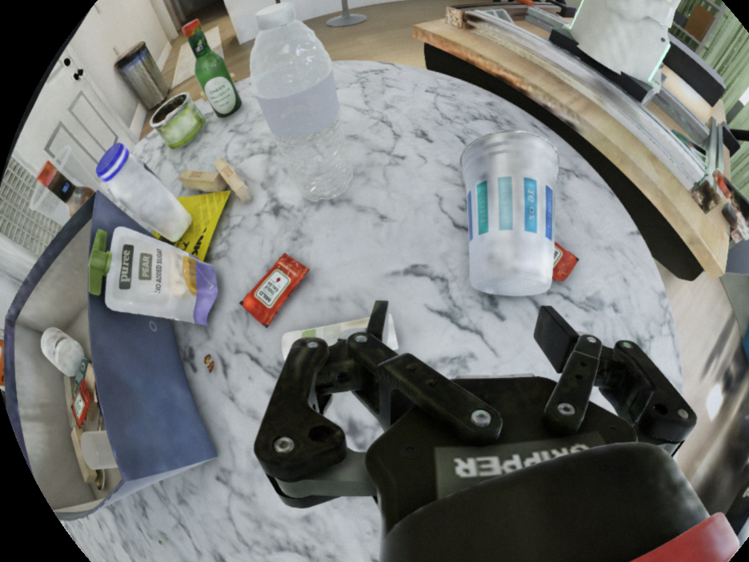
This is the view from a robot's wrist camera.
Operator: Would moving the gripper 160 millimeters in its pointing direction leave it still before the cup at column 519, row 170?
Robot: nope
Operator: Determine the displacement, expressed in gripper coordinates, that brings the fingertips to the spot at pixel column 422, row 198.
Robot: Measured from the fingertips in the gripper's own frame, the spot at pixel column 422, row 198 lies 0.7 inches left, 2.1 inches up and 6.0 inches forward.
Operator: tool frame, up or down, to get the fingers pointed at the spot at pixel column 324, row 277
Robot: To aim directly at the spot at pixel column 324, row 277, the end effector must shift, in its own frame, down.
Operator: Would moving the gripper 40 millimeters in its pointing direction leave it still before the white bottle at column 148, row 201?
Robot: yep
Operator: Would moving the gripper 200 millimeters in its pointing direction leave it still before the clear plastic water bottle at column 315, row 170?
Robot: nope
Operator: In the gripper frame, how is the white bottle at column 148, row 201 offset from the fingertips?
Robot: In the end effector's own frame, reaching the white bottle at column 148, row 201 takes a move of 11.4 inches left, 3.2 inches up and 2.4 inches forward.
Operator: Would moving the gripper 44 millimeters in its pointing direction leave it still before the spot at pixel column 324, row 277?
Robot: yep
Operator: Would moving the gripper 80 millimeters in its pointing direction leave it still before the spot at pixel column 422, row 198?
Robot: yep
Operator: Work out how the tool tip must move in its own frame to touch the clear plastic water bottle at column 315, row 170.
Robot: It's 4.5 inches left, 3.3 inches up and 4.2 inches forward.
